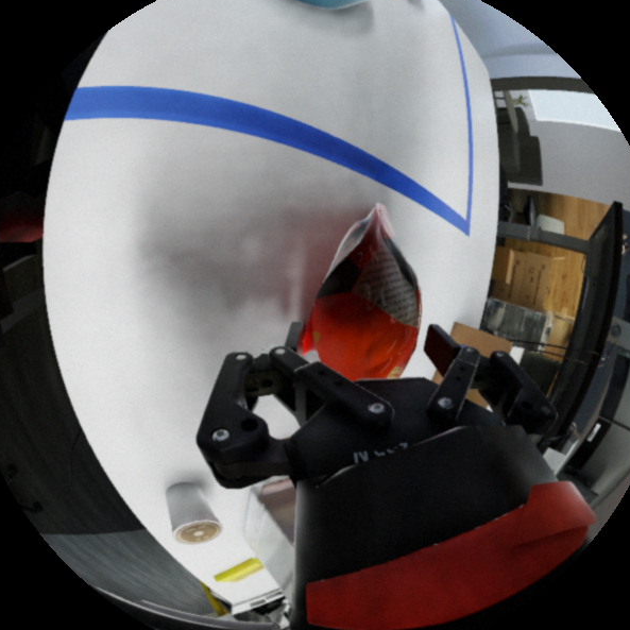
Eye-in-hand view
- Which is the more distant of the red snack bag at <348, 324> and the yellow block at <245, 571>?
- the yellow block
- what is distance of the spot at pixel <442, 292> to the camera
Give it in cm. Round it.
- about 34 centimetres
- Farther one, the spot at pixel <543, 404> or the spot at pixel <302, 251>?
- the spot at pixel <302, 251>
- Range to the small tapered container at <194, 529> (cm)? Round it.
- about 13 centimetres
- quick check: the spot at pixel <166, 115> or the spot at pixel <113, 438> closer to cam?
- the spot at pixel <166, 115>
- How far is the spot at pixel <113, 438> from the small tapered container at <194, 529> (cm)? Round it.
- about 10 centimetres
